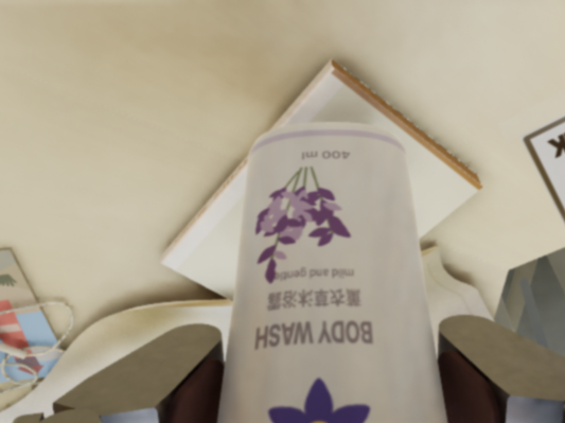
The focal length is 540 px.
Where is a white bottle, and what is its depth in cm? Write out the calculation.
Pixel: (316, 285)
Edges: (236, 272), (424, 272)
Span in pixels = 424 - 236 = 188 px
Physical span: about 6.7 cm
Depth = focal length * physical span / span in pixels = 540 * 6.7 / 188 = 19.2 cm
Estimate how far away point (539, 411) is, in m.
0.145
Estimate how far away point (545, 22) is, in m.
0.262
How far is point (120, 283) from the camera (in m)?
0.371
